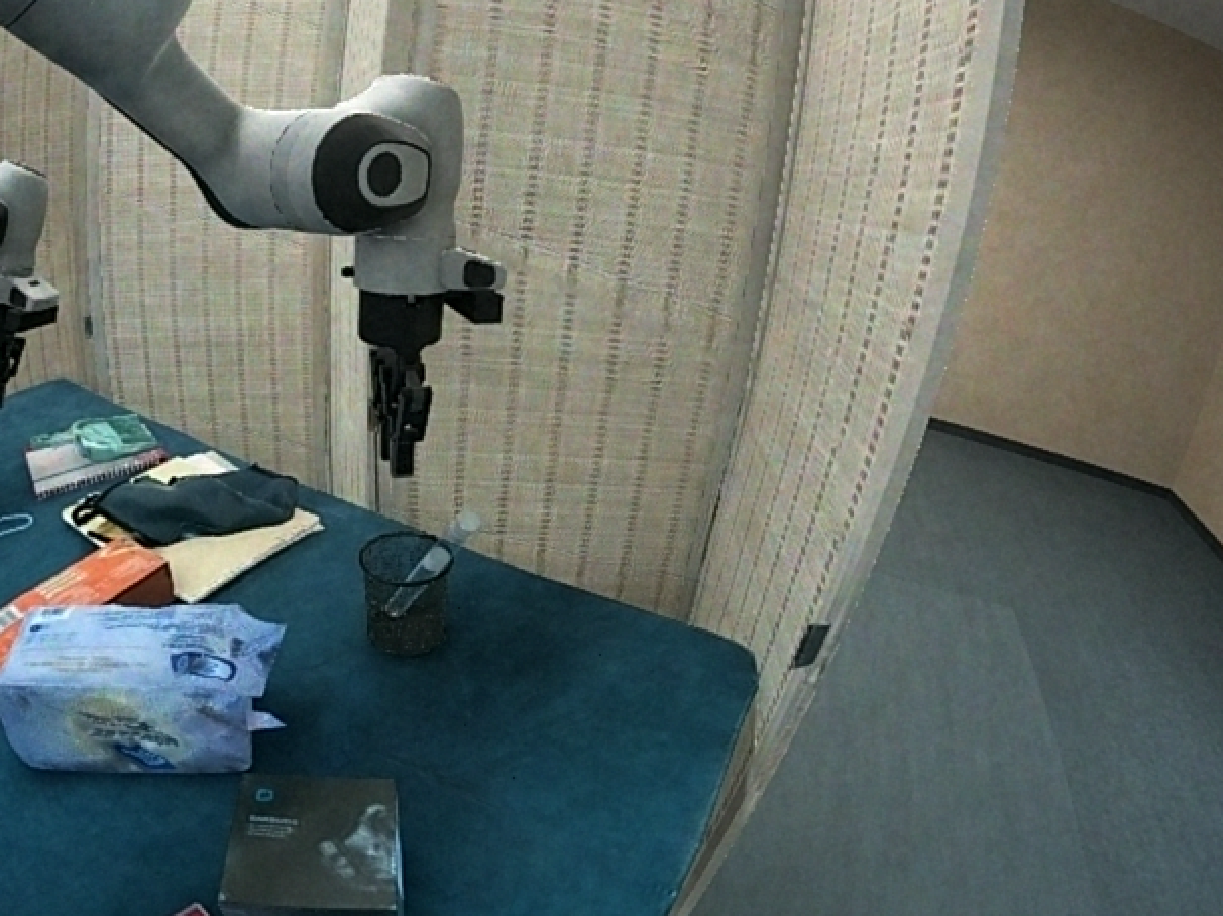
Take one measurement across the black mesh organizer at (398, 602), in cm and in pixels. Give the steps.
Physical size ≈ 12.8 cm
Edge pixels: (406, 530), (406, 659)
Size in the image = 659 - 530 = 129 px
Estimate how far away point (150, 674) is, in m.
0.430
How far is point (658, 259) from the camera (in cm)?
84.6
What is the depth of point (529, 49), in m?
0.705
